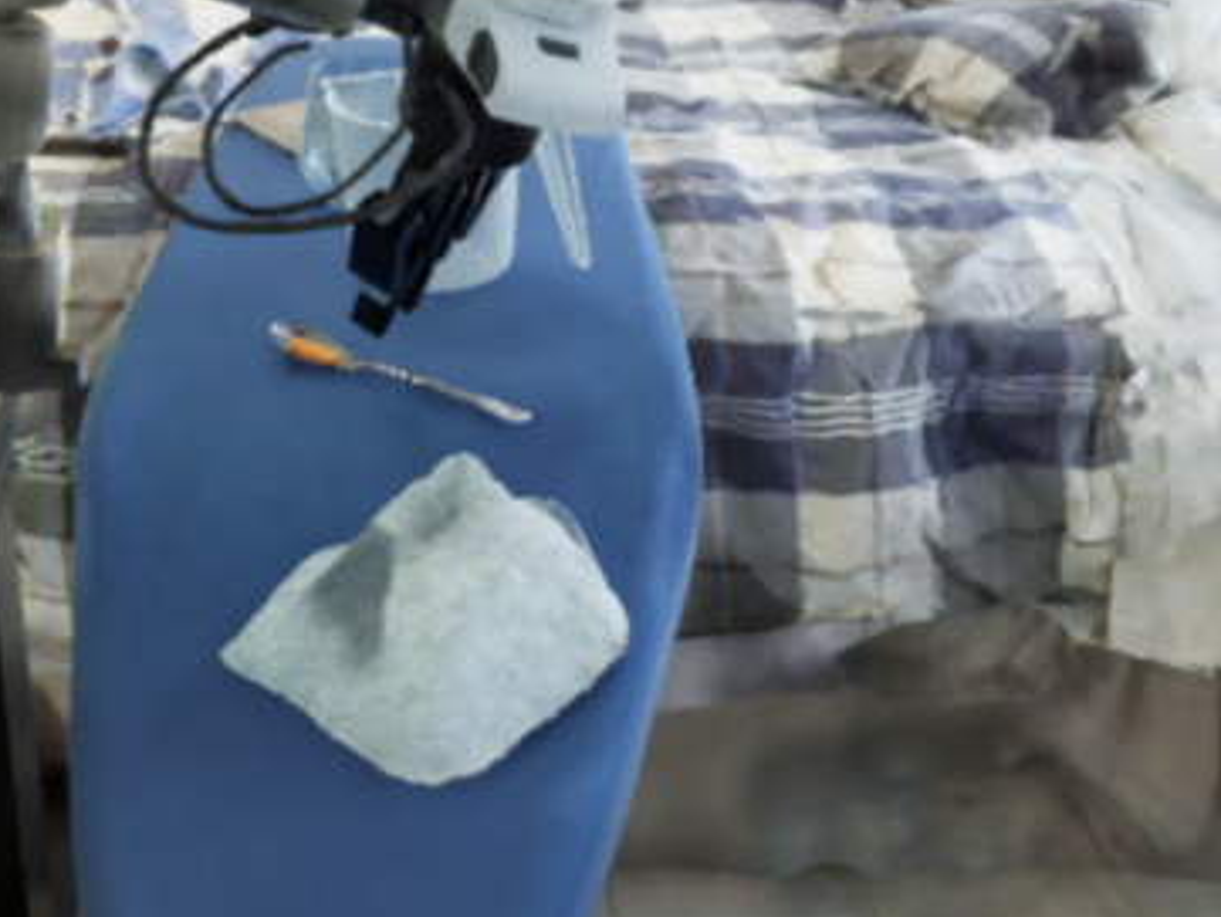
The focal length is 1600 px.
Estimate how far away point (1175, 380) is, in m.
1.600
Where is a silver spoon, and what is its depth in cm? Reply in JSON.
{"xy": [350, 360], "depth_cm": 92.9}
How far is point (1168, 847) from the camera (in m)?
1.862
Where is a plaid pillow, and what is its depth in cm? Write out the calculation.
Location: (1016, 86)
Opposite edges: (784, 67), (1173, 67)
Size in pixels = 1173 − 784 = 389 px
Real size ≈ 50.6 cm
Depth = focal length × real size / size in pixels = 1600 × 50.6 / 389 = 208.1 cm
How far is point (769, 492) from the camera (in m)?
1.581
